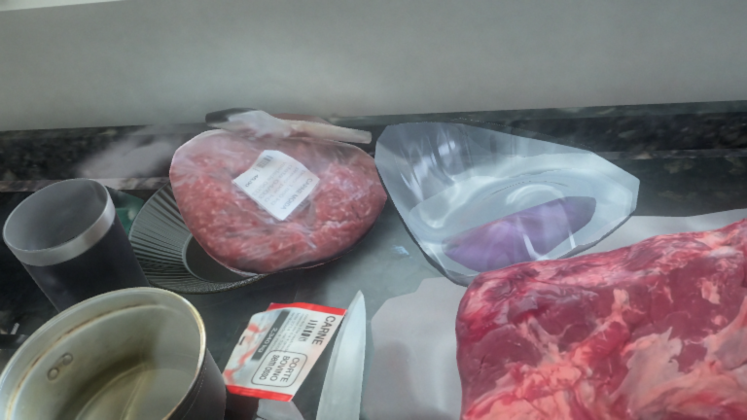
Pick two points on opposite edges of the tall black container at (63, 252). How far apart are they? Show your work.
Actual size ≈ 9.0 cm
Opposite edges: (26, 269), (122, 226)
Apparent size = √((122 - 26)² + (269 - 226)²) = 105 px
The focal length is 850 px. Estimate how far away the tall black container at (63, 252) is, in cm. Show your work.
Depth = focal length · actual size / apparent size = 850 · 9.0 / 105 = 72.9 cm
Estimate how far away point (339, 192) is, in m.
0.859
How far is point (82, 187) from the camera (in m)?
0.795
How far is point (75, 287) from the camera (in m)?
0.755
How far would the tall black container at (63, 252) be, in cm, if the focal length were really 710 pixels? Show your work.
Depth = focal length · actual size / apparent size = 710 · 9.0 / 105 = 60.9 cm
